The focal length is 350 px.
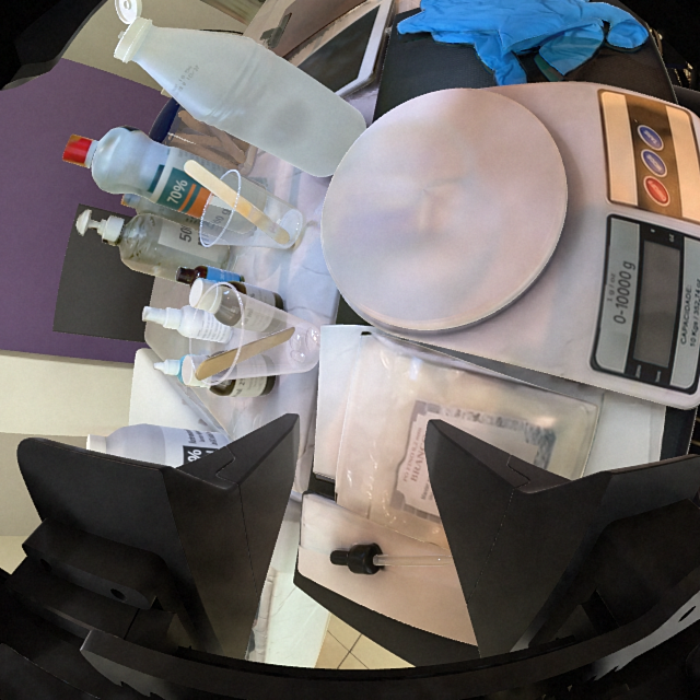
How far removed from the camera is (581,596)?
37 mm

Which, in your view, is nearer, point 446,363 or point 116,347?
point 446,363

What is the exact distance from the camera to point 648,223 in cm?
11.4

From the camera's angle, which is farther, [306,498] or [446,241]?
[306,498]

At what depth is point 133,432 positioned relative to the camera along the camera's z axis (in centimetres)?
31.1

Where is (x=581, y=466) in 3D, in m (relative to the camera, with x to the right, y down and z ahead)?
(0.111, 0.056, 0.138)

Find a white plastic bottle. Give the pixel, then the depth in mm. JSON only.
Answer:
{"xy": [257, 93], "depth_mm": 201}

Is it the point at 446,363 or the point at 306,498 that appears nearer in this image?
the point at 446,363

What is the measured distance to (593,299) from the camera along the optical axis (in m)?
0.127

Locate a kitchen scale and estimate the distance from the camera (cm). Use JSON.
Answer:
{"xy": [604, 276], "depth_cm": 12.4}

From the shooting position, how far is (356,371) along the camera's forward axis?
22.7 cm

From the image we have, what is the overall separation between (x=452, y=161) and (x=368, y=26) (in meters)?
0.300

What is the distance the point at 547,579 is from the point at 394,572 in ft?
0.589

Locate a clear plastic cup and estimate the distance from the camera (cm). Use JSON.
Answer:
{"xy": [246, 323], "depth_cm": 21.7}

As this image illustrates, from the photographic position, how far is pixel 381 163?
189 mm

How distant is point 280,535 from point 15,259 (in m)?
1.831

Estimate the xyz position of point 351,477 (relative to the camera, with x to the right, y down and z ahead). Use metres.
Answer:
(0.001, 0.082, 0.218)

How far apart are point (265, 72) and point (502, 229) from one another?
0.201 m

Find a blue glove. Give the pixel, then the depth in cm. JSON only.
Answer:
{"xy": [571, 43], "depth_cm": 13.4}

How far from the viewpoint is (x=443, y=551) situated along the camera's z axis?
0.173m

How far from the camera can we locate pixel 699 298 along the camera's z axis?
103mm
